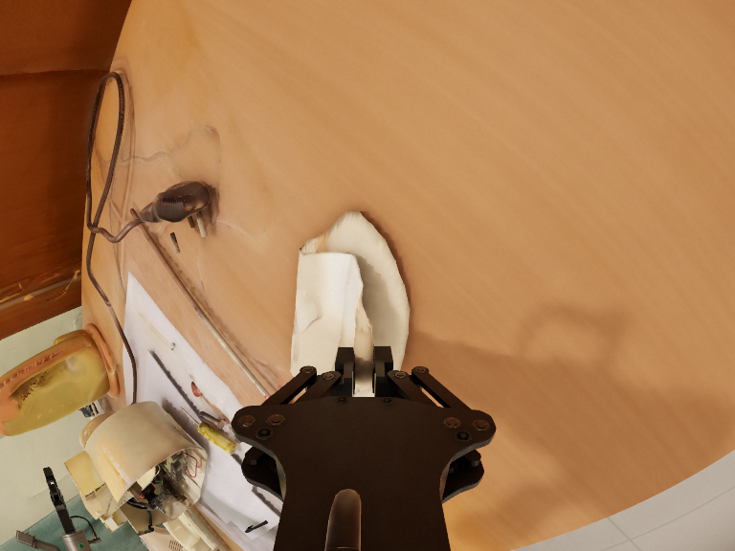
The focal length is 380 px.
Question: I need to know which of the long screwdriver at <169, 272> and the dark brown power cord at <175, 198> is farther from the camera. Tell me briefly.
Answer: The long screwdriver sits farther back.

Question: At what distance from the camera does the yellow container at <63, 377> appear? Tell me briefly.
Answer: Estimated at 46.2 cm.

Question: Could you estimate how far the small yellow handled screwdriver at <219, 437> is from the camera? Tell me briefly.
Answer: Depth: 35.7 cm.

